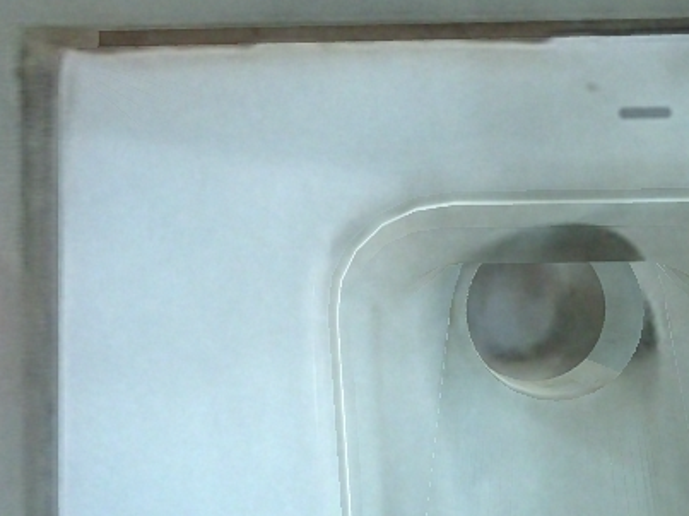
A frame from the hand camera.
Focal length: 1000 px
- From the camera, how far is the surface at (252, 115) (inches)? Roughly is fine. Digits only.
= 16
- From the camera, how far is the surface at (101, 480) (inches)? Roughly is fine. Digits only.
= 16
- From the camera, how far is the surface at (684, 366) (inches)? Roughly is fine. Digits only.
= 20
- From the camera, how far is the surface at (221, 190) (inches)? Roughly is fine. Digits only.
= 16
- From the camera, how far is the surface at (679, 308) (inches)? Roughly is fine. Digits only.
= 20
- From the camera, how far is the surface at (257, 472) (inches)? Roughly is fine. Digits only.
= 16
